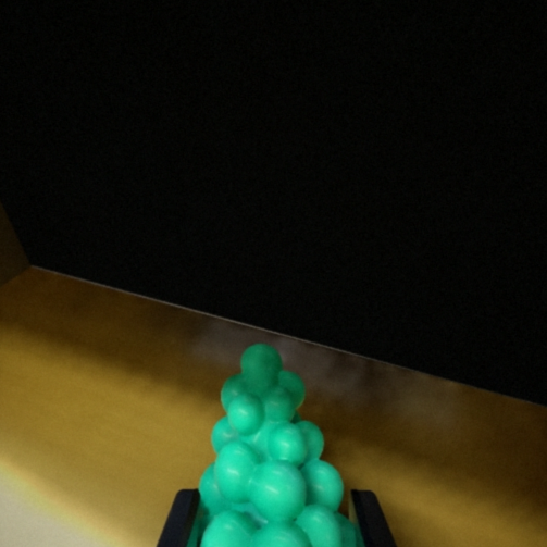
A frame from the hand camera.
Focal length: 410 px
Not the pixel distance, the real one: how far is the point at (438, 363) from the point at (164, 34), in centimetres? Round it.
About 16 cm
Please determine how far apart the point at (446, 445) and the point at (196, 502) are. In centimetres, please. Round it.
About 10 cm
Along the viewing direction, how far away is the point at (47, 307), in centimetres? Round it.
About 21 cm
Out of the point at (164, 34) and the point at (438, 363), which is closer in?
The point at (164, 34)
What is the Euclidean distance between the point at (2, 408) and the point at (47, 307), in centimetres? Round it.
About 6 cm
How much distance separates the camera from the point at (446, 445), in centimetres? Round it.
About 15 cm
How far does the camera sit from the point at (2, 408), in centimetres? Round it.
About 17 cm
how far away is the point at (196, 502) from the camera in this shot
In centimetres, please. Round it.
About 10 cm
